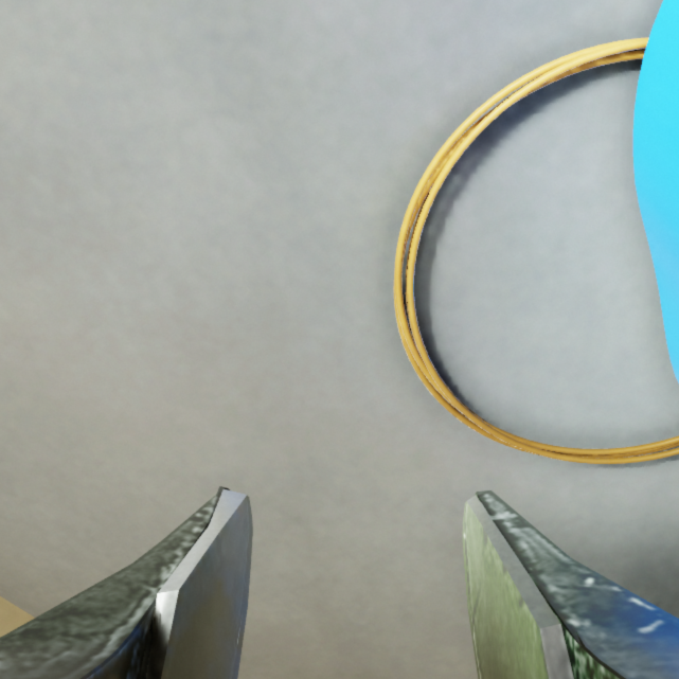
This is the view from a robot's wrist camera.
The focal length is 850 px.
### what depth is point <587, 144> at
(Unit: centimetres) Digits only.
20.4

### If you measured straight from point <29, 269> to the coiled strands at pixel <573, 66> with a ruler, what would you get (centimetres)? Digits only.
14.7

### How far is point <608, 451> located from point <346, 528> (centimetres)? Digits only.
8.4

### Can you tell if the coiled strands at pixel <573, 66> is more than 50 cm away from the camera?
nope

### Tell me the distance between the camera and point <608, 451>. (Unit: centimetres) Digits only.
24.6

